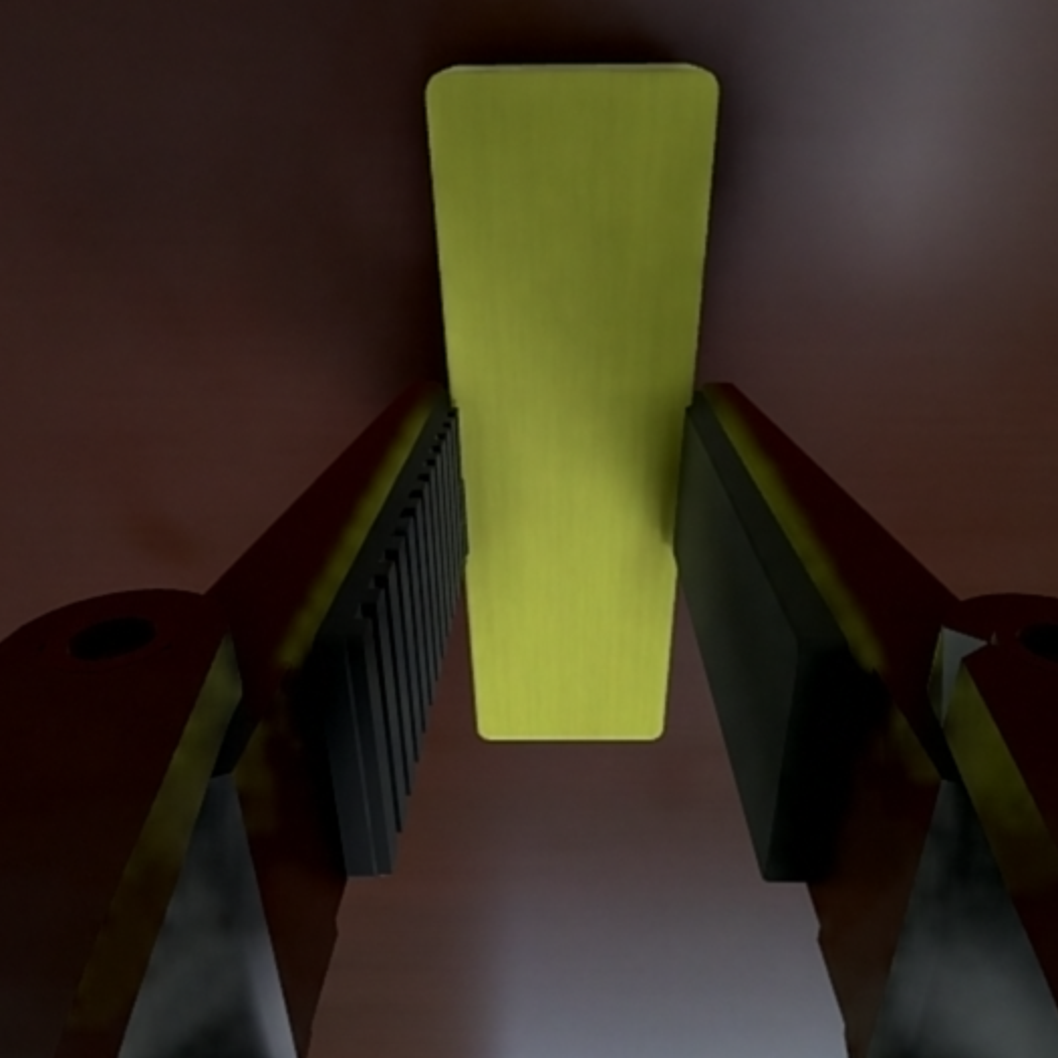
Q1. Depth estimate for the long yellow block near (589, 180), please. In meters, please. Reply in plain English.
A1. Relative to the camera, the long yellow block near (589, 180) sits at a depth of 0.085 m.

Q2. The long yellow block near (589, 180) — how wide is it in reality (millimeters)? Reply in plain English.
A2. The long yellow block near (589, 180) has a width of 28 mm.

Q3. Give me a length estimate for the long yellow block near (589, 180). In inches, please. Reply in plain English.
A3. The overall length of the long yellow block near (589, 180) works out to 3.4 in.

